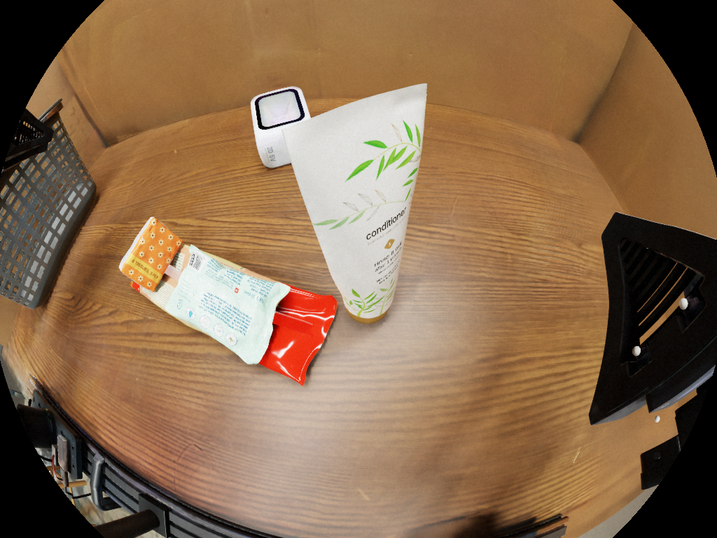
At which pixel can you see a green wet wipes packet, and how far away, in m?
(249, 330), 0.204 m

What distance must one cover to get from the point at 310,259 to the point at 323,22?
0.470 m

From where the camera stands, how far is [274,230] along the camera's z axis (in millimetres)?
309

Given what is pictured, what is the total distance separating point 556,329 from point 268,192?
428 mm

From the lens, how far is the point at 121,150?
489 millimetres

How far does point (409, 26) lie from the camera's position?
327mm

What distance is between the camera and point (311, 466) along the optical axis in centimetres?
18.4

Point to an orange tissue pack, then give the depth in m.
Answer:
(154,244), 0.219 m

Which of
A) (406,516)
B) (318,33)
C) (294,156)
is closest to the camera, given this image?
(294,156)

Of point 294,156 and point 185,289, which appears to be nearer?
point 294,156

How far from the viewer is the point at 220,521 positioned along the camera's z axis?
0.139 m

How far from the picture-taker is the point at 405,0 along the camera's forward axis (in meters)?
0.277

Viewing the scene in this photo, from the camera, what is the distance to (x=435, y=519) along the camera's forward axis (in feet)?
0.498

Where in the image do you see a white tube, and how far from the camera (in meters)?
(356,230), 0.124 meters

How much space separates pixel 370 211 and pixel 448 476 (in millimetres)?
244

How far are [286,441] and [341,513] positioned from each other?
0.090 metres

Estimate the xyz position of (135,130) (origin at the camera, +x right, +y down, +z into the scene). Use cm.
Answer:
(-71.9, -44.6, 50.9)

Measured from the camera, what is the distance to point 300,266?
0.284 m

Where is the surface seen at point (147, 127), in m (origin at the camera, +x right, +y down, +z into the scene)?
(-0.658, -0.442, 0.512)

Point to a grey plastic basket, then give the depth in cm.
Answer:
(86, 197), 33.5 cm

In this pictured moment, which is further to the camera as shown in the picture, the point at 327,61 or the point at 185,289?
the point at 327,61
